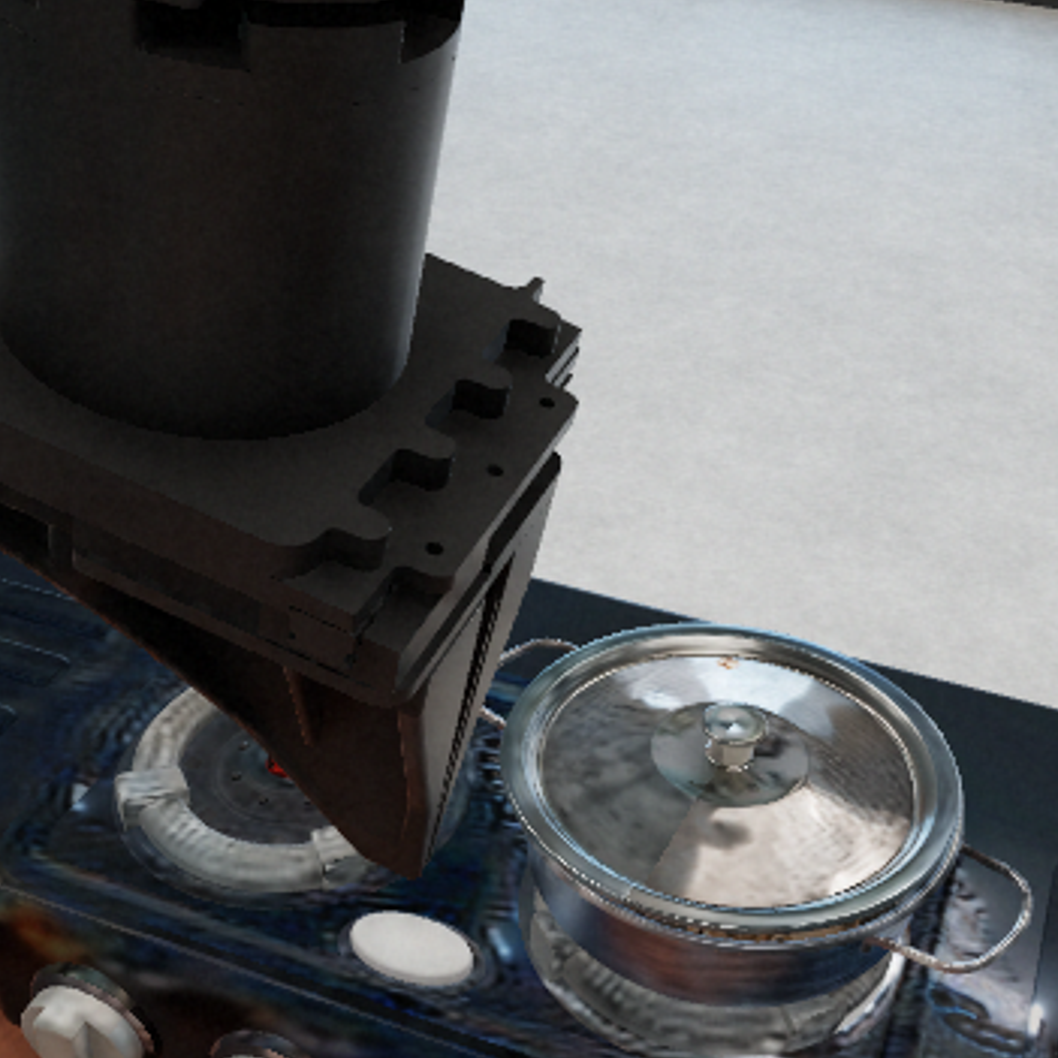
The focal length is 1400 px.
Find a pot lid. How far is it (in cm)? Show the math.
Pixel: (637, 715)
Edges: (501, 779), (958, 779)
Apparent size = 958 - 501 = 457 px
Actual size ≈ 9.8 cm
Distance = focal length · actual size / apparent size = 1400 · 9.8 / 457 = 30.0 cm
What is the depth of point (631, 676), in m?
0.330
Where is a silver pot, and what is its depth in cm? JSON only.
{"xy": [670, 950], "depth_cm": 28.0}
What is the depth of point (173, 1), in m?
0.142
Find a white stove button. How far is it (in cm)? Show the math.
Pixel: (438, 950)
Edges: (353, 929), (473, 969)
Apparent size = √((473 - 353)² + (969 - 929)²) = 126 px
Actual size ≈ 2.9 cm
Distance = focal length · actual size / apparent size = 1400 · 2.9 / 126 = 32.2 cm
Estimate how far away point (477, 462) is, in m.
0.199
